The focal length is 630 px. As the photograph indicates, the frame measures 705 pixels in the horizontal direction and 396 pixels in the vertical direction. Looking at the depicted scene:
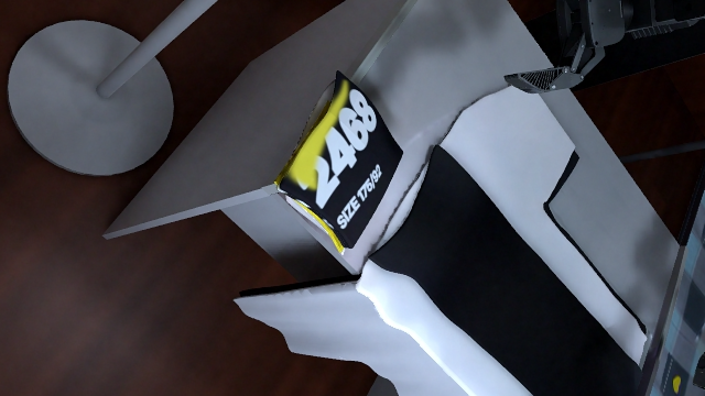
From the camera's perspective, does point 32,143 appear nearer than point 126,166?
Yes

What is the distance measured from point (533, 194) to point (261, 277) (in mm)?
756

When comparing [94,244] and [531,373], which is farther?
[94,244]

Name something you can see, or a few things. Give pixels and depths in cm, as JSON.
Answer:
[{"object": "black garment", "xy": [468, 293], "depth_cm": 92.4}, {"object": "standing fan", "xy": [88, 92], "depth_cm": 130.4}, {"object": "folded garment", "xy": [323, 98], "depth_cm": 77.8}, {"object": "cloth", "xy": [567, 169], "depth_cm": 113.4}, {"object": "folded black shirt", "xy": [346, 183], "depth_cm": 76.3}]

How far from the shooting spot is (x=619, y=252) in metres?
1.205

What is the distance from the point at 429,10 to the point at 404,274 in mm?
414

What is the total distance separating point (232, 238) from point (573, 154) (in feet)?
2.649

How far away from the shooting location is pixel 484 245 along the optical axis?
95.8 centimetres

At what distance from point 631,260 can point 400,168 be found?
1.971 ft

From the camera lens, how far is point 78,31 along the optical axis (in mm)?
1348

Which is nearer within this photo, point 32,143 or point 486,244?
point 486,244

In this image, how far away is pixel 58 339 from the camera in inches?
50.00

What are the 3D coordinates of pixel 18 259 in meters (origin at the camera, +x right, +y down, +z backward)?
(-0.660, 0.121, -1.245)

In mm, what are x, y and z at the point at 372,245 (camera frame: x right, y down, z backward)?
(27, 65, -850)

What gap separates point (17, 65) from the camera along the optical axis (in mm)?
1270

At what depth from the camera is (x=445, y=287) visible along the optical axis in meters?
0.898

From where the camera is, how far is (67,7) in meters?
1.365

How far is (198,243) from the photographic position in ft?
4.833
